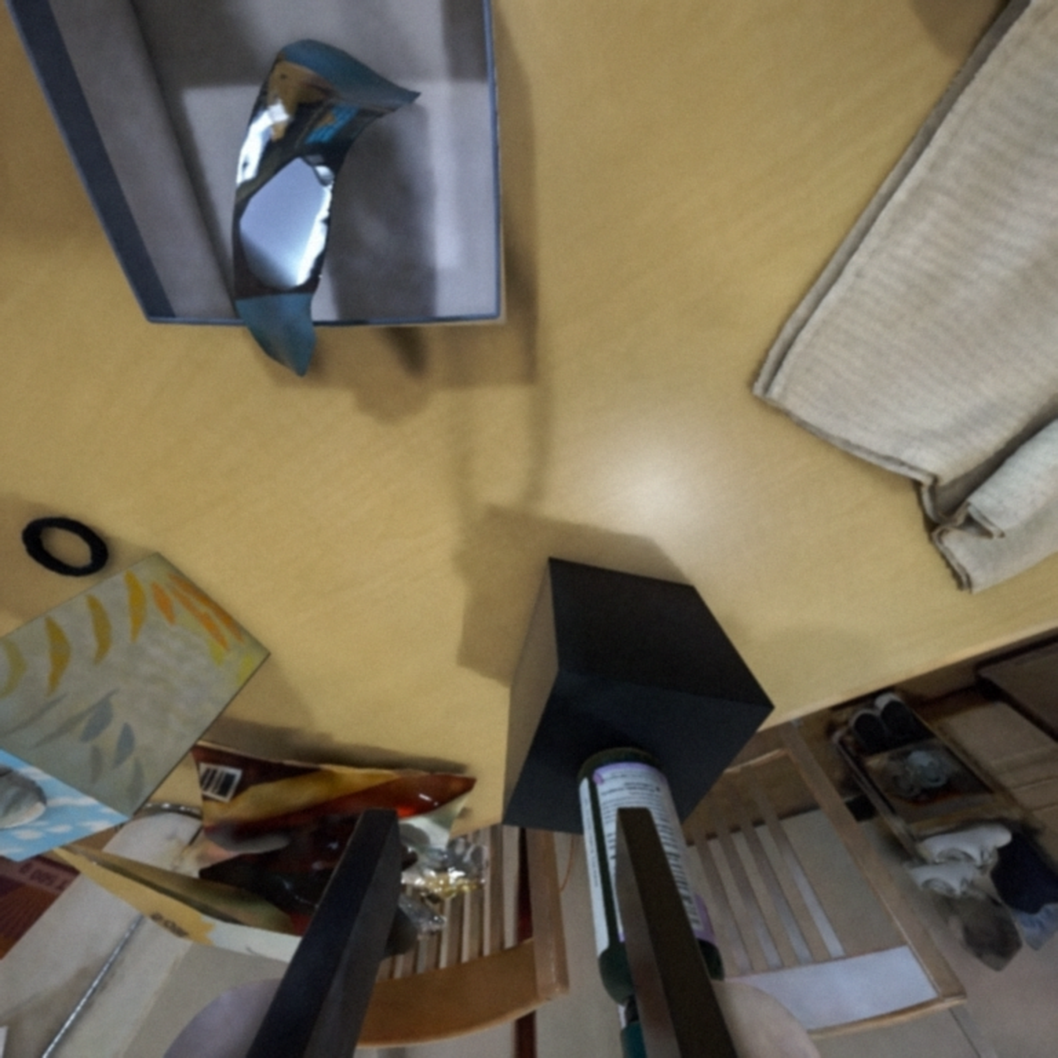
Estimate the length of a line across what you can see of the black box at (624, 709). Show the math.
True size: about 16.6 cm
Endpoints: (511, 687), (751, 735)
Size in the image = sqrt((751 - 511)^2 + (735 - 687)^2) = 245 px
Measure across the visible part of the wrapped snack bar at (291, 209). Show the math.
True size: about 12.4 cm
Endpoints: (245, 322), (355, 58)
Size in the image = sqrt((355 - 245)^2 + (322 - 58)^2) = 286 px
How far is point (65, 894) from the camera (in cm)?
37.8
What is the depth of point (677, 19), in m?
0.158
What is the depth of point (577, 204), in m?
0.186
